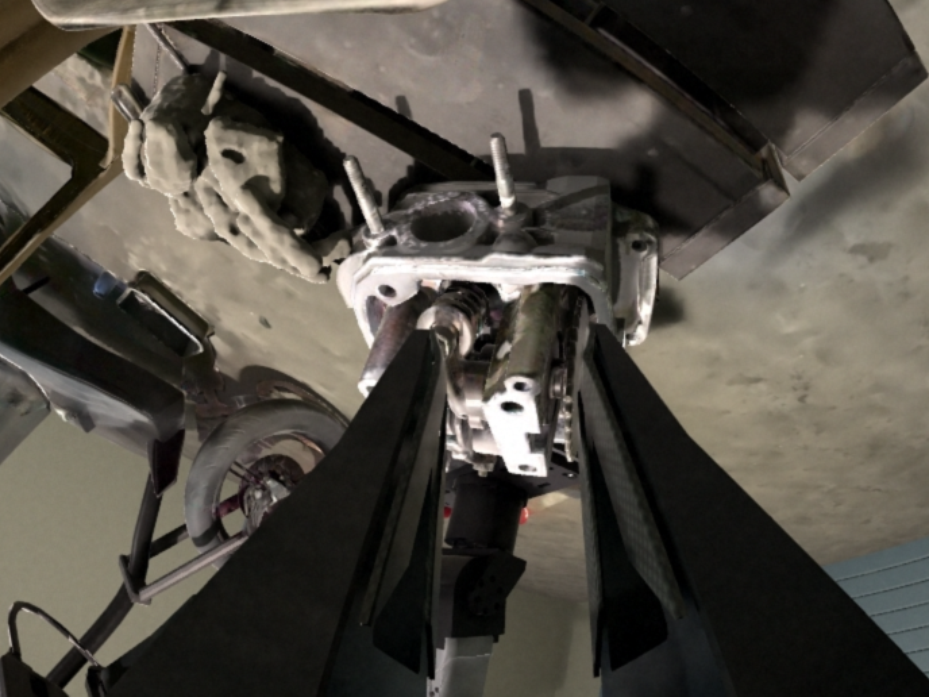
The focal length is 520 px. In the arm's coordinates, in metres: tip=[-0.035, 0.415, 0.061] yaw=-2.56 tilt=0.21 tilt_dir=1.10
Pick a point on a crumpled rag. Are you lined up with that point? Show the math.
Crumpled rag: at (234, 150)
Going straight down, the gripper lands at: (576, 62)
Error right in the picture ≈ -0.137 m
Error up in the picture ≈ -0.027 m
Picture right, in the arm's axes = (cos(yaw), sin(yaw)) = (cos(-2.56), sin(-2.56)) = (-0.836, -0.549)
Picture up, in the arm's axes = (-sin(yaw), cos(yaw)) = (0.549, -0.836)
Move = error right × picture right + error up × picture up = -0.137 × (-0.836, -0.549) + (-0.027) × (0.549, -0.836) = (0.100, 0.098) m
New position = tip + move = (-0.035, 0.415) + (0.100, 0.098) = (0.065, 0.513) m
Length of the move = √(0.100² + 0.098²) = 0.140 m
Lined up (within 0.02 m)? 0.140 ≥ 0.02, so no
